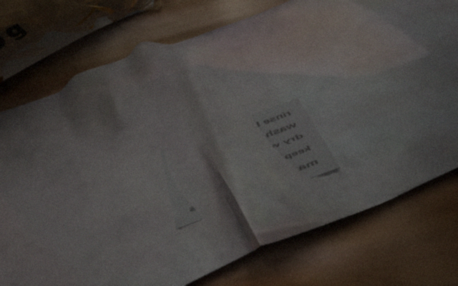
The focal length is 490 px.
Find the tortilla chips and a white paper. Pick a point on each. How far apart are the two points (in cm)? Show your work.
Tortilla chips: at (80, 22), depth ≈ 27.9 cm
White paper: at (301, 144), depth ≈ 18.7 cm
Difference across the image ≈ 13.1 cm
Depth difference = 27.9 - 18.7 = 9.2 cm
Distance = √(difference across the image² + depth difference²) = √(13.1² + 9.2²) = 16.0 cm
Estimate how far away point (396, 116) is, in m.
0.191
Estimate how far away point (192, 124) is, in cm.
20.7
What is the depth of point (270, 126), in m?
0.199
